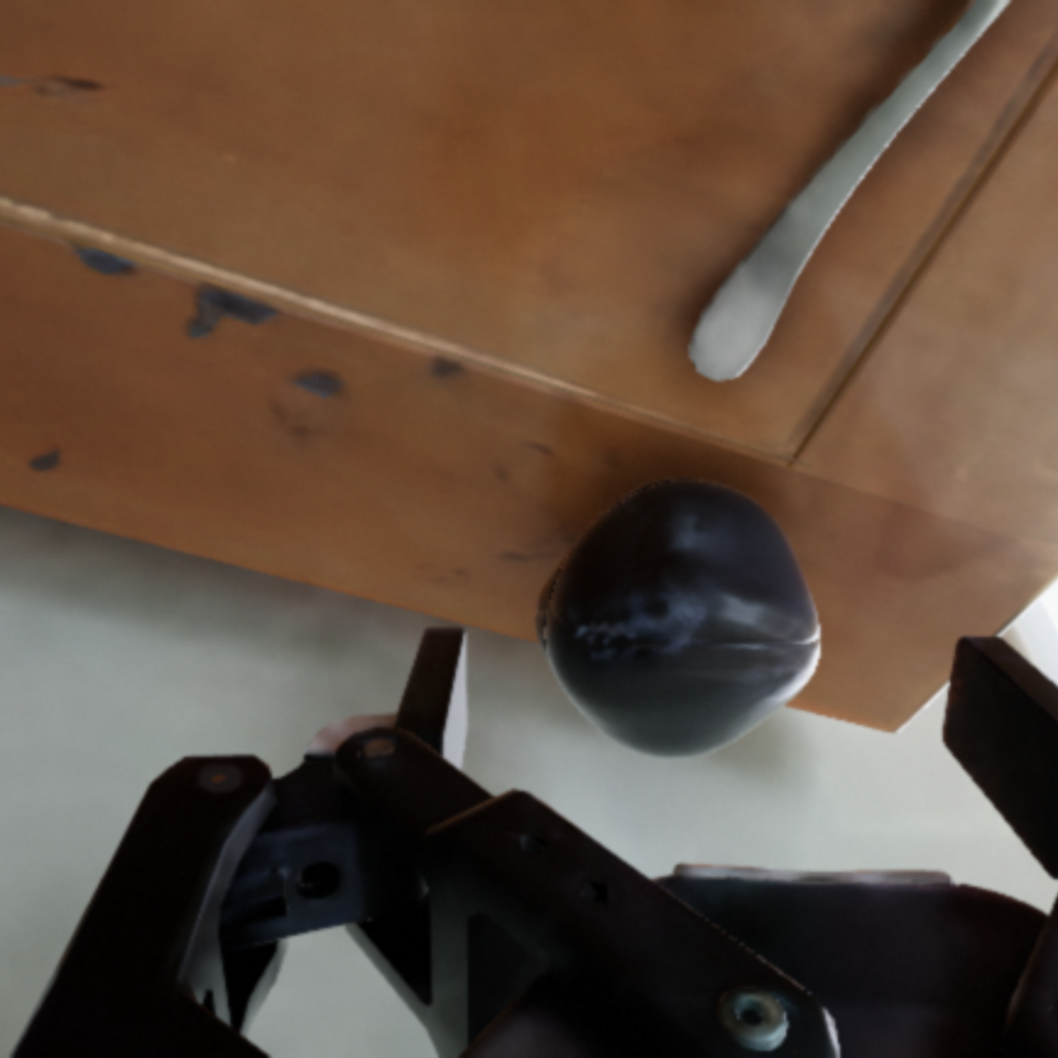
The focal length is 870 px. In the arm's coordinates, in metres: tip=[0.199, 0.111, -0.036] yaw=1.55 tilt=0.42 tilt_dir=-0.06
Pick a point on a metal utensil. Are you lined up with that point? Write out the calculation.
Metal utensil: pixel (755, 307)
Where the gripper would land: (671, 491)
Offset right in the picture: about 0.010 m
Offset up in the picture: about 0.048 m
Picture right, in the arm's axes = (cos(yaw), sin(yaw)) = (cos(1.55), sin(1.55)) = (0.021, 1.000)
Picture up, in the arm's axes = (-sin(yaw), cos(yaw)) = (-1.000, 0.021)
Move = offset right * picture right + offset up * picture up = 0.010 * (0.021, 1.000) + 0.048 * (-1.000, 0.021) = (-0.048, 0.011) m
Target = tip + move = (0.199, 0.111) + (-0.048, 0.011) = (0.151, 0.122) m
Distance to move = sqrt((-0.048)^2 + 0.011^2) = 0.049 m
Lined up (within 0.02 m)? 0.049 >= 0.02, so no
